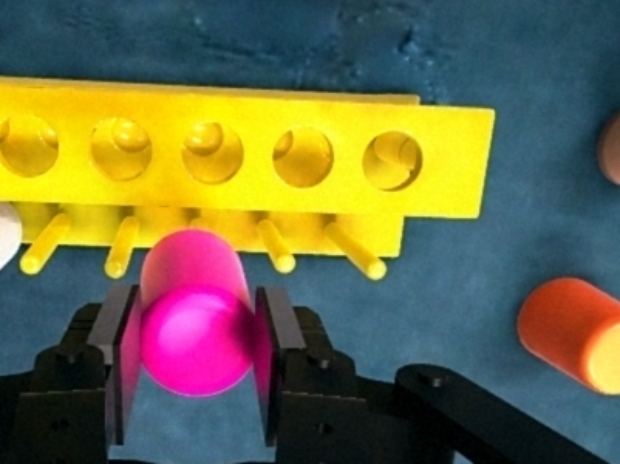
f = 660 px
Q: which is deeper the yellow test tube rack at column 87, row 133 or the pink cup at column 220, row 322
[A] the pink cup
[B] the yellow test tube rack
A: B
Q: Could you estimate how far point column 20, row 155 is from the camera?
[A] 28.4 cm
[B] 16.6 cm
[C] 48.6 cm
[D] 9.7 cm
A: A
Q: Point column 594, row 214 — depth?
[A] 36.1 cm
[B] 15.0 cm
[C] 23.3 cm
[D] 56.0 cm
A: A
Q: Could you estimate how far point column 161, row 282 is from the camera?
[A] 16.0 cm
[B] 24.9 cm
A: A
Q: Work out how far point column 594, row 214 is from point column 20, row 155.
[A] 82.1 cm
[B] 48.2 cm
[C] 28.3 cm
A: C
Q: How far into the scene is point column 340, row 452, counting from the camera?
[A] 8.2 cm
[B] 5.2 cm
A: A
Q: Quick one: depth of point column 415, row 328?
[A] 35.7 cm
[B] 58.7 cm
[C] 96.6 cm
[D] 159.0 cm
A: A
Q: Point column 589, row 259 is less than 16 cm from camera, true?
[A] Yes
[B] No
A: B
